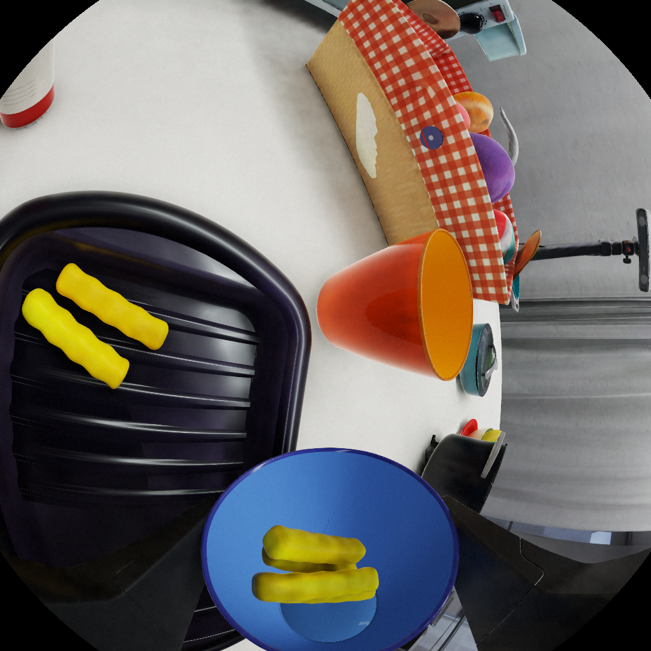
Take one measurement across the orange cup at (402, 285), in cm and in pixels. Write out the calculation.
Physical size ≈ 6.5 cm
Edges: (383, 364), (415, 236)
Size in the image = √((415 - 383)² + (364 - 236)²) = 132 px
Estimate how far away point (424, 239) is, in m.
0.112
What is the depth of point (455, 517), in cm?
6.1
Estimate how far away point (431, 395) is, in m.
0.291
